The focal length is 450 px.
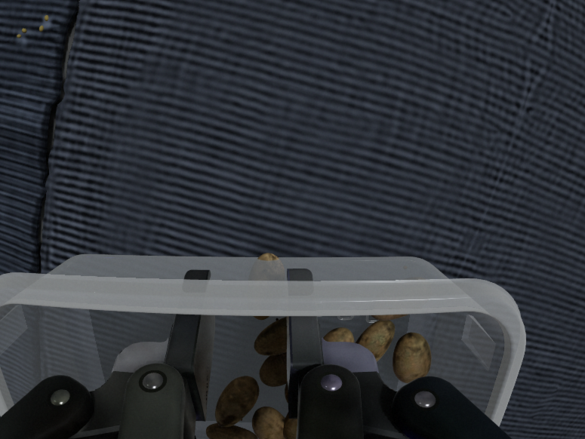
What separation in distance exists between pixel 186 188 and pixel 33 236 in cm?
6.0

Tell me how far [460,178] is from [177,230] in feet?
0.308

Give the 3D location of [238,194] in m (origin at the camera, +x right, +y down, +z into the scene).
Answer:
(-0.017, -0.008, 0.139)

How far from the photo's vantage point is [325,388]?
0.082 meters

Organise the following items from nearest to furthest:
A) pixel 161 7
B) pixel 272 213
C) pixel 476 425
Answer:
pixel 476 425
pixel 161 7
pixel 272 213

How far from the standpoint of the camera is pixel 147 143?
0.132 m

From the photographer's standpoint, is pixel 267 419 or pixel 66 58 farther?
pixel 267 419

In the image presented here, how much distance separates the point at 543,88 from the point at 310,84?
0.079m

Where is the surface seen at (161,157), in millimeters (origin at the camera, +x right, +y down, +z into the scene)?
(-40, -19, 134)

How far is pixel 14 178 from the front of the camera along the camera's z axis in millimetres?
134

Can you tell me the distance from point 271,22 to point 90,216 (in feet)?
0.279

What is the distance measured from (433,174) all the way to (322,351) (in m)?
0.071

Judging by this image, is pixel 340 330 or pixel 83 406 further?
pixel 340 330

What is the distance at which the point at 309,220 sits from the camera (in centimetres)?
14.2

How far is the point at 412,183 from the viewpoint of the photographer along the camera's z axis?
139 mm

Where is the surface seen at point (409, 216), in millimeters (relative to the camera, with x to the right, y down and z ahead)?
(38, -1, 143)

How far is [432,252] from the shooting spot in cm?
14.7

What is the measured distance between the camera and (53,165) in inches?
5.19

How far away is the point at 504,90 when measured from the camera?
130 mm

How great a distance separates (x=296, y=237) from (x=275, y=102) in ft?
0.141

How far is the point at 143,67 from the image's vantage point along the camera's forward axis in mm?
125

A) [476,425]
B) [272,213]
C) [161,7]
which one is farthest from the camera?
[272,213]

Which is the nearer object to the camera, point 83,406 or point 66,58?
point 83,406
